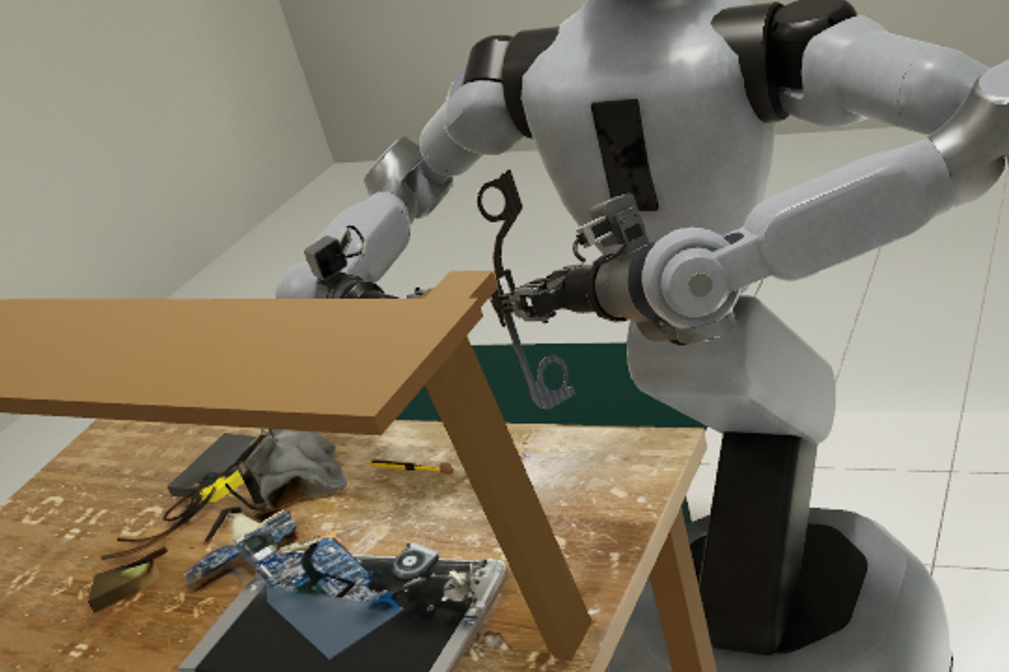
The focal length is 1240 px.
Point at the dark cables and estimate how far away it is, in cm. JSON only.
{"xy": [181, 519], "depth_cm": 170.7}
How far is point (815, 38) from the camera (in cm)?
135.2
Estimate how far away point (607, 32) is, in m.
1.47
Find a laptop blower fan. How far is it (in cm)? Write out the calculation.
Location: (411, 570)
Endpoints: (395, 579), (427, 547)
Size in the image = √((427 - 395)² + (579 - 547)²) = 45 px
Physical size ≈ 5.7 cm
Distance = focal length × physical size / size in the image = 1240 × 5.7 / 45 = 157.1 cm
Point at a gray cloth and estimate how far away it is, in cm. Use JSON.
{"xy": [295, 460], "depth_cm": 170.6}
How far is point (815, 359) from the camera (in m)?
1.95
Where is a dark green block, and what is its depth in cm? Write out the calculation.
Location: (103, 585)
Endpoints: (87, 597), (154, 564)
Size in the image = √((154 - 87)² + (597 - 564)²) = 75 px
Physical size ≈ 9.1 cm
Distance = focal length × physical size / size in the image = 1240 × 9.1 / 75 = 150.5 cm
